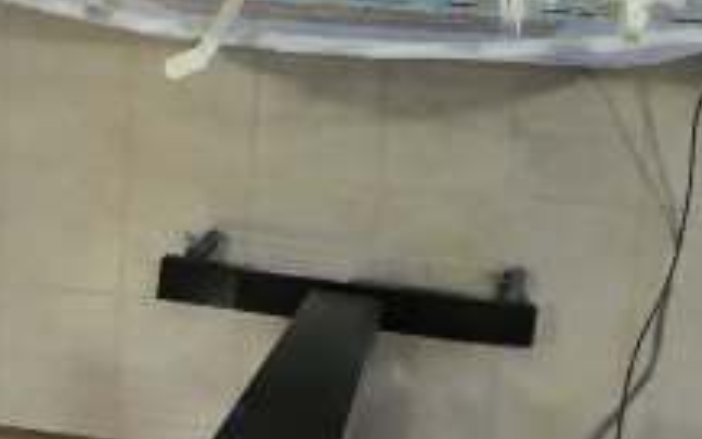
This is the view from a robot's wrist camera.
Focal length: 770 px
(1) From the camera's point of view, is the spot at pixel x=40, y=245 more than 0.63 m away? (Y/N)
Solution: Y
(2) From the camera's point of view, is the spot at pixel x=287, y=115 more than 0.9 m away? (Y/N)
Solution: Y
(3) From the camera's point of view, is the spot at pixel x=1, y=53 more than 0.7 m away? (Y/N)
Solution: Y
